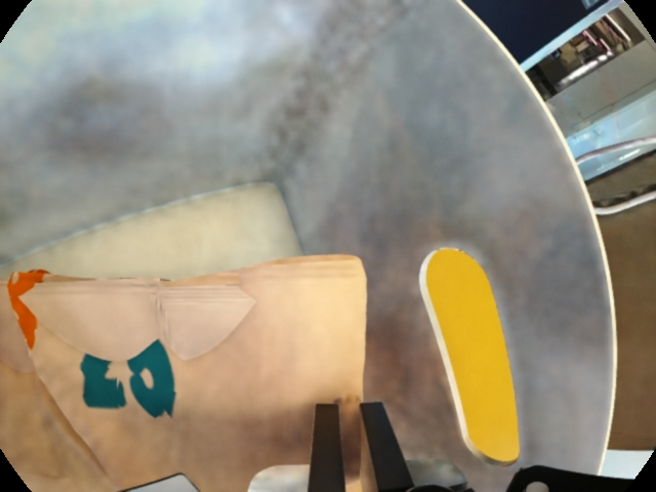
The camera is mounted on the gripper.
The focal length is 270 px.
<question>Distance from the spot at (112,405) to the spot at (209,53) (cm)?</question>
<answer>13.5</answer>
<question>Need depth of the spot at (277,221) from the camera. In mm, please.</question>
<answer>176</answer>
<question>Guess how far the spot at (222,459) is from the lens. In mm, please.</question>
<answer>66</answer>
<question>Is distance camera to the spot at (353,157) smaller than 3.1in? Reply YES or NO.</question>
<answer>NO.</answer>
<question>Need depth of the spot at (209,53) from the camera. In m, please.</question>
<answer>0.068</answer>
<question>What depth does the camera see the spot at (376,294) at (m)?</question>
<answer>0.119</answer>
